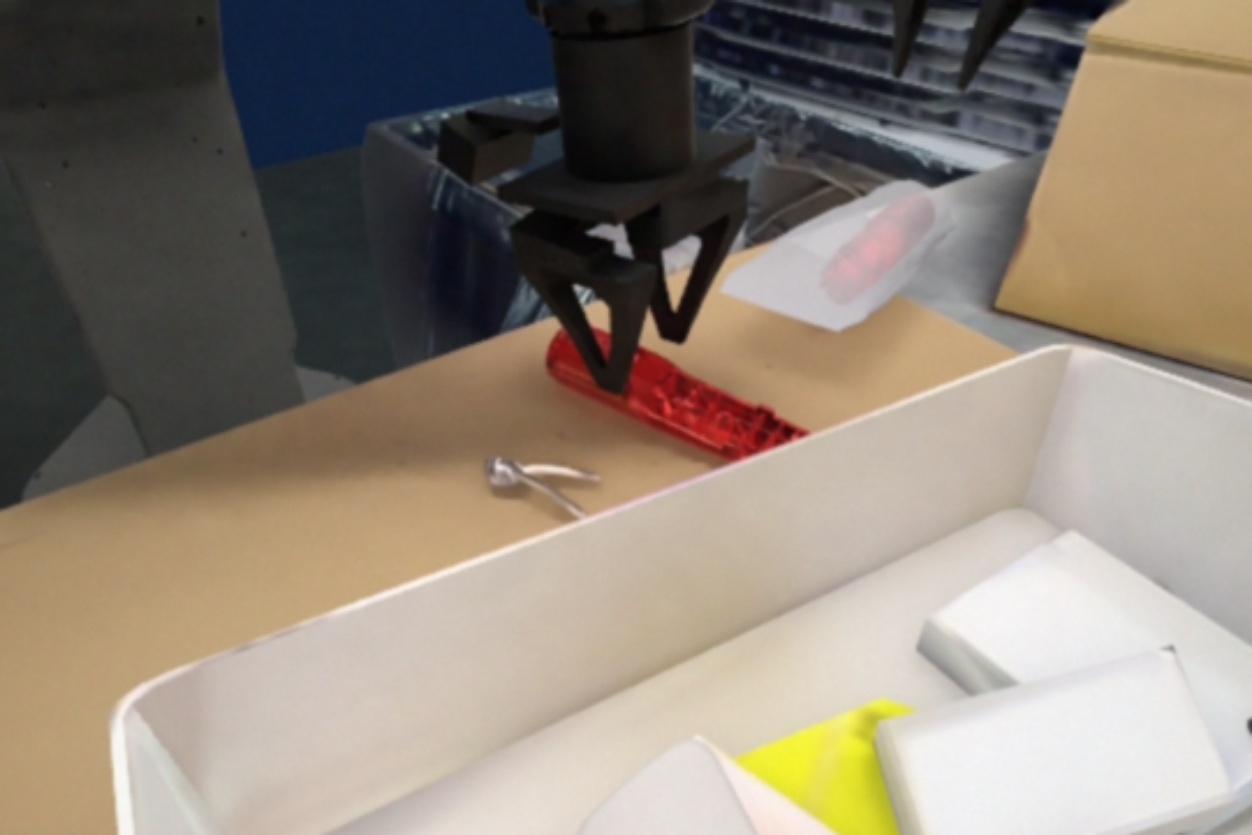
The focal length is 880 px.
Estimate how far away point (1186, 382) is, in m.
0.33
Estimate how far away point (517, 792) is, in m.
0.29
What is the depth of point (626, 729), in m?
0.31
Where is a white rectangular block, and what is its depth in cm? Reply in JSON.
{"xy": [1116, 743], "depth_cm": 26.7}
